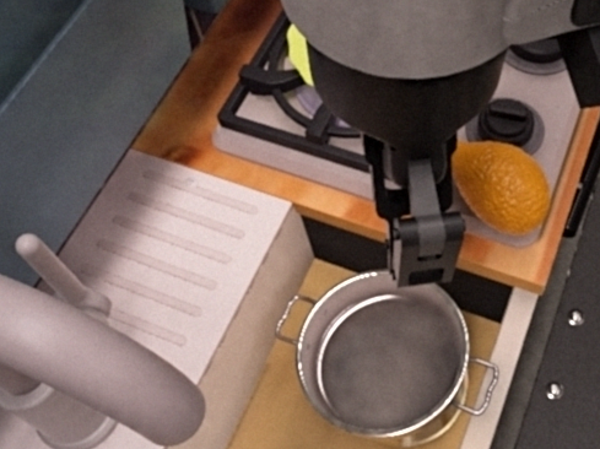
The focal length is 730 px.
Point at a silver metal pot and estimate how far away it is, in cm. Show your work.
Pixel: (376, 356)
Edge pixels: (300, 385), (466, 328)
Apparent span = sqrt((466 - 300)**2 + (385 - 328)**2) = 176 px
True span ~ 10.7 cm
Depth = focal length * true span / apparent span = 730 * 10.7 / 176 = 44.4 cm
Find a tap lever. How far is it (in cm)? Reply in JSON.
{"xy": [44, 261], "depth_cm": 35.0}
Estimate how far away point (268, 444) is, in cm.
50.8
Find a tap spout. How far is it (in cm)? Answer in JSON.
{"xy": [28, 342], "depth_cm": 21.7}
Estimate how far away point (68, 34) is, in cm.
35.5
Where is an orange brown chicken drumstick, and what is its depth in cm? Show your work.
Pixel: (525, 201)
Edge pixels: (490, 226), (508, 145)
Apparent span = sqrt((508 - 490)**2 + (226 - 145)**2) = 83 px
True span ~ 5.0 cm
Depth = focal length * true span / apparent span = 730 * 5.0 / 83 = 44.0 cm
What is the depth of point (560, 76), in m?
0.516
